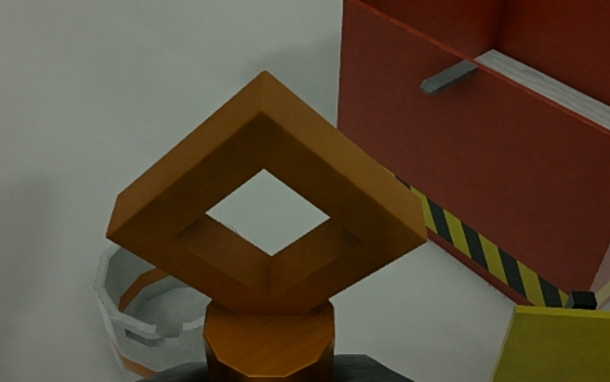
(1) Is the spot at pixel (148, 191) or the spot at pixel (74, 320) the nearer one?
Solution: spot at pixel (148, 191)
(2) Tell me which of the spot at pixel (24, 231) and the spot at pixel (125, 81) sits nearer to the lens.
Solution: spot at pixel (24, 231)
(3) What depth does the camera see the spot at pixel (57, 310) at in cm? Digits only.
Solution: 31.7
(4) The spot at pixel (449, 145) closer than 20 centimeters to the lens? Write 1 for yes and 0 for no.
Solution: 0
(5) what is distance of the spot at pixel (126, 0) to the camera
Use cm. Digits only.
Solution: 55.2
(6) Based on this photo, what's the distance between the spot at pixel (24, 231) and the spot at pixel (126, 0) in cm? Digits only.
Solution: 26.4
